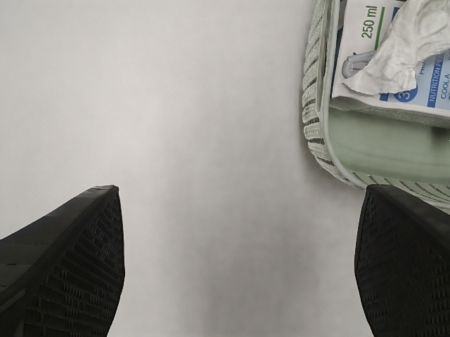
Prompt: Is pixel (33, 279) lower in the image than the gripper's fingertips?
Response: Yes

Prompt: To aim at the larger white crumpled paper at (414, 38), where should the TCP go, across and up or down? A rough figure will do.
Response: 10 cm to the right, 1 cm up

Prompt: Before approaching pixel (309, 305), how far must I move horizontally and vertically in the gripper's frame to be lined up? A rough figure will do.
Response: 5 cm to the right, 16 cm down

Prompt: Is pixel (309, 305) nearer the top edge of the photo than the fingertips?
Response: No

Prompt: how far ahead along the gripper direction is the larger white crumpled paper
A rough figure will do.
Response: About 18 cm

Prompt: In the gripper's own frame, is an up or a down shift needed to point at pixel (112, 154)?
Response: Down

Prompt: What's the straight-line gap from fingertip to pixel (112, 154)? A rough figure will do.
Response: About 22 cm

